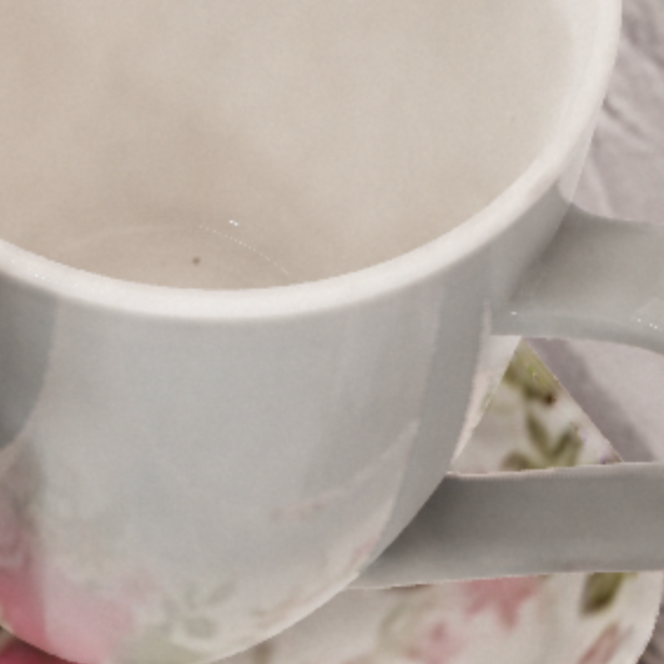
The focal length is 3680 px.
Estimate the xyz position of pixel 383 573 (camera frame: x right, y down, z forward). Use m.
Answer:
(0.006, 0.027, 0.412)

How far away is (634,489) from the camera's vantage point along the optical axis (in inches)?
15.33

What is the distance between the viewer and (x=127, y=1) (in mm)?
415

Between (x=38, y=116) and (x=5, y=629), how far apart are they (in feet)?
0.20

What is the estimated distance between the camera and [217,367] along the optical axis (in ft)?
1.12

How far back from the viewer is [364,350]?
1.130 ft

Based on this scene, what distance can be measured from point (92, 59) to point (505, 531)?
0.07m

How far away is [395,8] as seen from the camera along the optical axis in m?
0.40

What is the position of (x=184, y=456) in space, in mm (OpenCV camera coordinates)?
(-14, 12, 355)

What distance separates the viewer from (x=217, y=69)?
0.42 m

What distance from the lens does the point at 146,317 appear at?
0.33 metres

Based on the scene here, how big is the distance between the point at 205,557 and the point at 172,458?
23 millimetres

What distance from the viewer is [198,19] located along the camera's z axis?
16.44 inches
